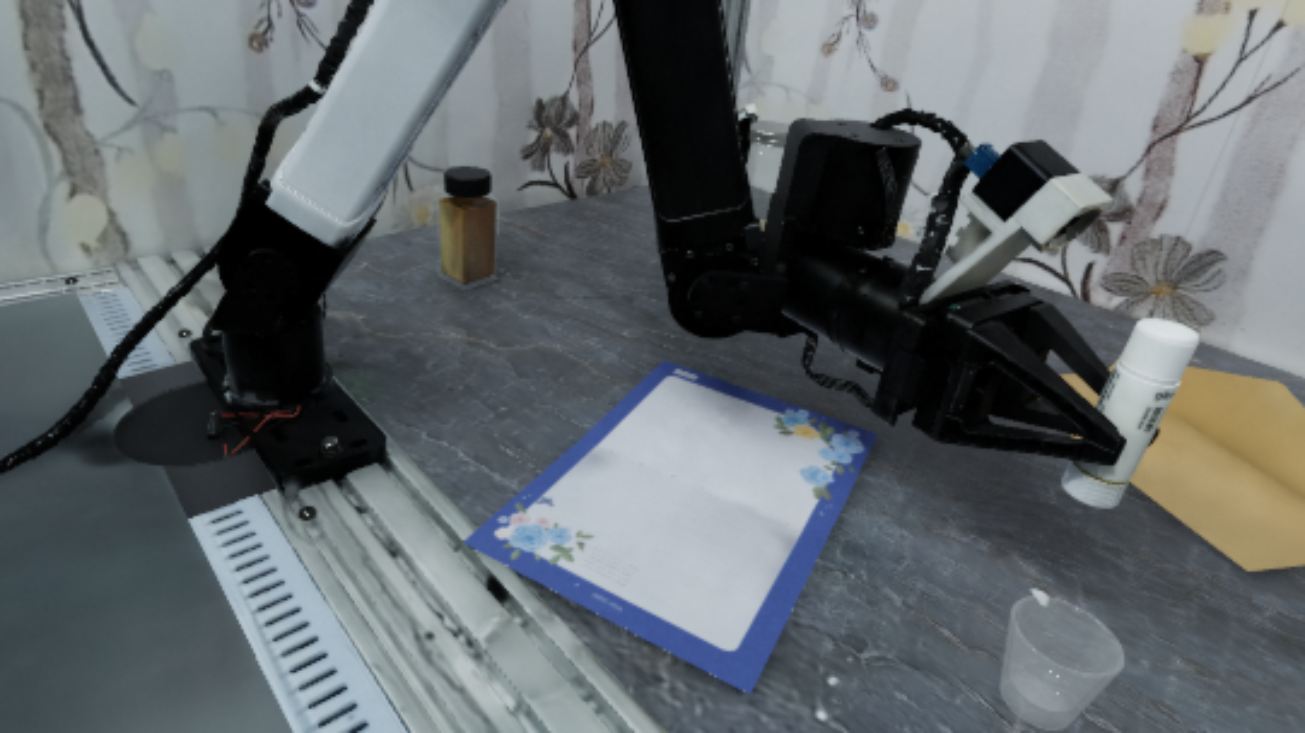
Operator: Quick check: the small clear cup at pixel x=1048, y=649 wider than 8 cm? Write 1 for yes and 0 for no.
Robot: 0
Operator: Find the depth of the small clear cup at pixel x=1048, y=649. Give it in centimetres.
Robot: 37 cm.
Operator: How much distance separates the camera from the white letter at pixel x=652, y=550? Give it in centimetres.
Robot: 44 cm.
